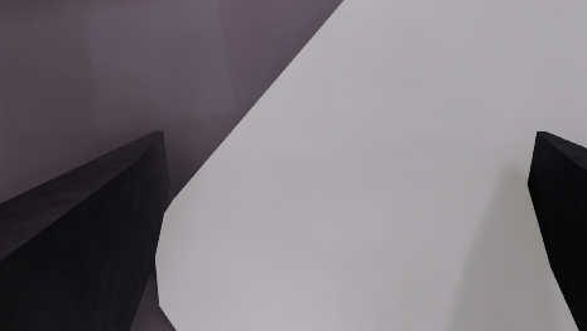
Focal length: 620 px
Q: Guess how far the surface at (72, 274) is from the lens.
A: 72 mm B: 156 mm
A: A
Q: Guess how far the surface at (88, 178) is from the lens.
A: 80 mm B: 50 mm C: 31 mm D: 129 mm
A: A
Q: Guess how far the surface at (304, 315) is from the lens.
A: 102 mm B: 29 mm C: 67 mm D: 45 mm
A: A
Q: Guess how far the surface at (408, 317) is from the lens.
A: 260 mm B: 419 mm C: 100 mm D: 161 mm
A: C
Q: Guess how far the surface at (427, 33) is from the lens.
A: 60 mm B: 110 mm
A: B
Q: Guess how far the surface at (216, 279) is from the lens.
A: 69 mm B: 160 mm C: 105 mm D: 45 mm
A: C
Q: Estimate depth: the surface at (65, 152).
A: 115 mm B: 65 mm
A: A
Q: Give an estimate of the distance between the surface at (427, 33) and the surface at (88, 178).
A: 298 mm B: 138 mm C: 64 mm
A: C
